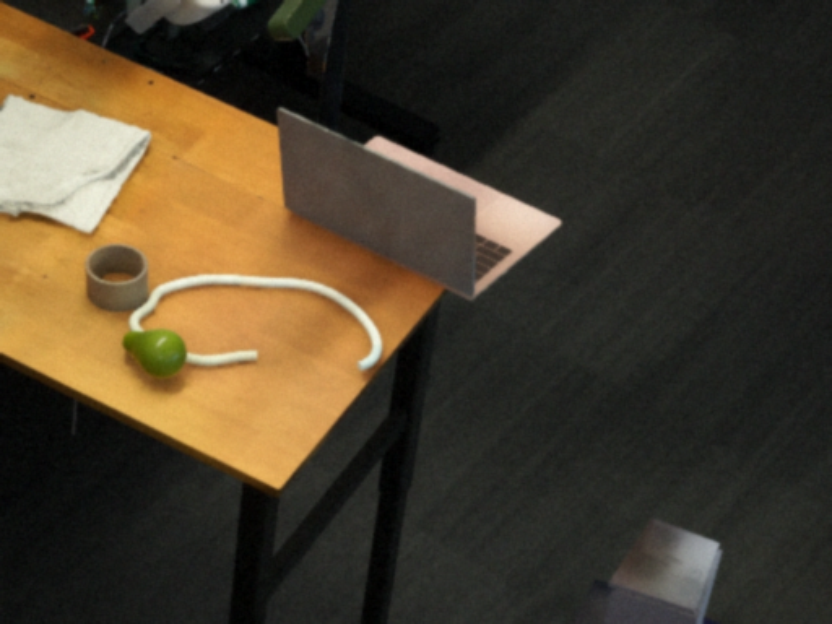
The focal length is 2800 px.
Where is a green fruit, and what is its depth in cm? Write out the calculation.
Position in the image: (150, 346)
Endpoints: (154, 330), (154, 376)
Size in pixels = 376 − 330 = 46 px
Physical size ≈ 6.0 cm
Depth = focal length × physical size ÷ size in pixels = 2800 × 6.0 ÷ 46 = 365.2 cm
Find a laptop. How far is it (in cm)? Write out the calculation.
Position in the image: (402, 225)
Endpoints: (279, 151), (518, 261)
Size in pixels = √((518 − 279)² + (261 − 151)²) = 263 px
Physical size ≈ 36.5 cm
Depth = focal length × physical size ÷ size in pixels = 2800 × 36.5 ÷ 263 = 388.6 cm
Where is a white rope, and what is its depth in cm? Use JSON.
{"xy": [169, 286], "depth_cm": 375.7}
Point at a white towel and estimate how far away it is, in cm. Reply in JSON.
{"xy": [86, 179], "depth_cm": 388.9}
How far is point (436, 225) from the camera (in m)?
3.722
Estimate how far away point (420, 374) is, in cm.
406.9
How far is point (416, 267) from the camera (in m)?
3.819
